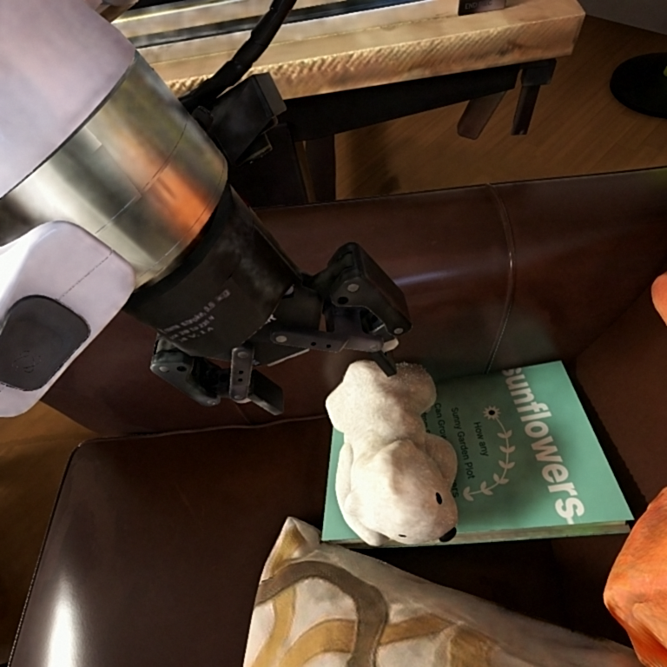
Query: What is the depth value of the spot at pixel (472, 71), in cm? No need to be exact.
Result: 37
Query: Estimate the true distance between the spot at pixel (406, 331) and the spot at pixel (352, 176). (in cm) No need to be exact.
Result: 123
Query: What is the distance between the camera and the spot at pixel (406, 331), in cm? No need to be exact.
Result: 23
